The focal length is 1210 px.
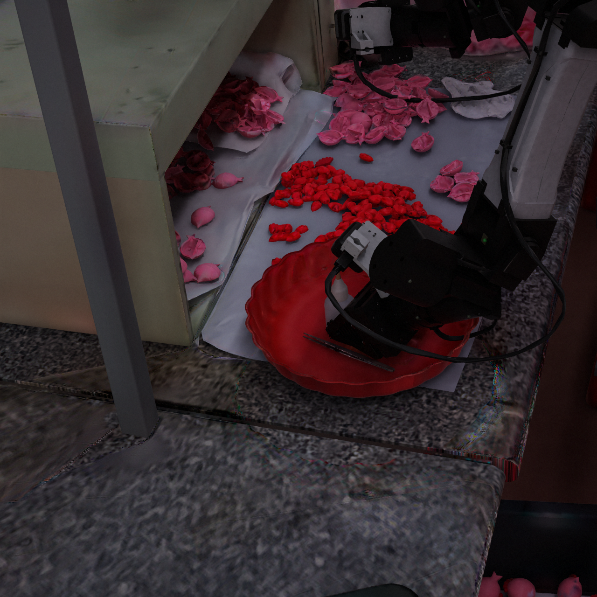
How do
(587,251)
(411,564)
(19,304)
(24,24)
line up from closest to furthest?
1. (24,24)
2. (411,564)
3. (19,304)
4. (587,251)

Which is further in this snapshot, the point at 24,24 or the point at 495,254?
the point at 495,254

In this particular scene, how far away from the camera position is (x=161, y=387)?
130.9 cm

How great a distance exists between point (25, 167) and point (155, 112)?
0.520ft

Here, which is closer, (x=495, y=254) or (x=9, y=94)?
(x=495, y=254)

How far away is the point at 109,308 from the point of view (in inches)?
45.06

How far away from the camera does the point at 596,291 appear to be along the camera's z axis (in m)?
2.488

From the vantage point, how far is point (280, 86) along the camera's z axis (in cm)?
172.2

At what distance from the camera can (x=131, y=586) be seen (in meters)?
1.105

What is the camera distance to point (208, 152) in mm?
1647

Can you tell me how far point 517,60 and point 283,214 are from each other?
0.495m

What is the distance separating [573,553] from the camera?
4.325ft

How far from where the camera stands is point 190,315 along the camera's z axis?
1345 millimetres

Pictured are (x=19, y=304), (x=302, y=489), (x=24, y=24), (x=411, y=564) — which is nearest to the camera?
(x=24, y=24)

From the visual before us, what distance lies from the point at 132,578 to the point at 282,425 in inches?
9.13

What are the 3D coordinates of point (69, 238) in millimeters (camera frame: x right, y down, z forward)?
(-245, -64, 1301)

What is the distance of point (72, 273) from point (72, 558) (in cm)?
33.7

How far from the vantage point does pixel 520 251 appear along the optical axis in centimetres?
114.3

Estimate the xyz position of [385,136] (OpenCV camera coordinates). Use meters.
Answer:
(0.118, -0.221, 1.661)

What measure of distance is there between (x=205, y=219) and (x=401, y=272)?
0.430 meters

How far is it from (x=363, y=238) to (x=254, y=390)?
0.674ft

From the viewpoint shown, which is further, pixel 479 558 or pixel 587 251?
pixel 587 251

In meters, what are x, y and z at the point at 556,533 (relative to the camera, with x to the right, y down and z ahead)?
(0.278, 0.253, 1.306)
